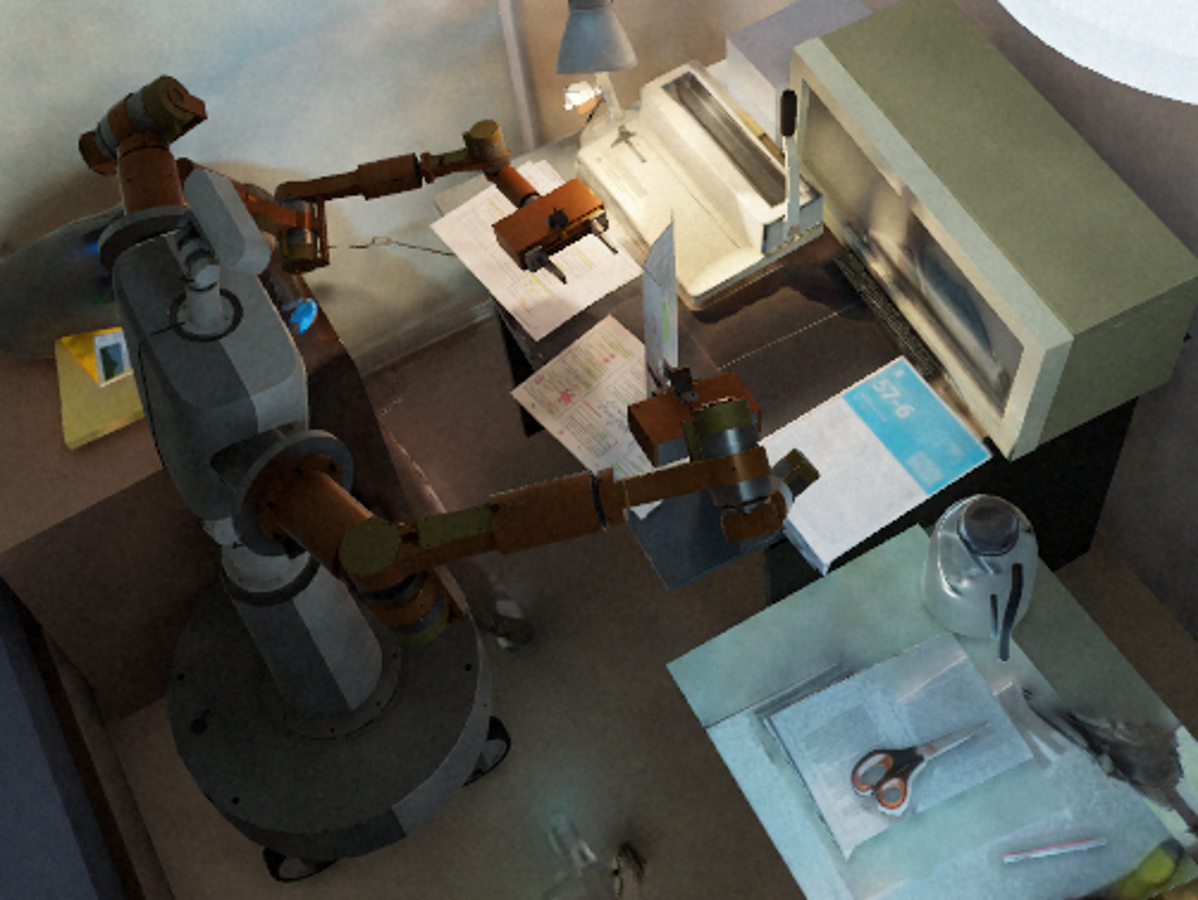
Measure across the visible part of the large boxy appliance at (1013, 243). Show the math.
True size: about 69.6 cm
Edge pixels: (845, 26), (1133, 398)
Apparent size = sqrt((1133 - 845)^2 + (398 - 26)^2) = 470 px
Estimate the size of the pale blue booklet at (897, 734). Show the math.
True size: about 30.3 cm
Edge pixels: (802, 788), (987, 685)
Apparent size = sqrt((987 - 802)^2 + (788 - 685)^2) = 212 px
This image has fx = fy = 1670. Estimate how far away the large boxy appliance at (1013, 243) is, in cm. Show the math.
Depth = focal length * true size / apparent size = 1670 * 69.6 / 470 = 247.3 cm
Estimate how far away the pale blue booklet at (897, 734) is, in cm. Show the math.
Depth = focal length * true size / apparent size = 1670 * 30.3 / 212 = 238.7 cm
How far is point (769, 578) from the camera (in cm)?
248.5
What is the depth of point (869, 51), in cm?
255.0
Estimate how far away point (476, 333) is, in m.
3.626
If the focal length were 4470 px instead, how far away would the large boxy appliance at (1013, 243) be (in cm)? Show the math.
Depth = focal length * true size / apparent size = 4470 * 69.6 / 470 = 661.9 cm
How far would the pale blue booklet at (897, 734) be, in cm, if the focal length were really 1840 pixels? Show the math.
Depth = focal length * true size / apparent size = 1840 * 30.3 / 212 = 263.0 cm
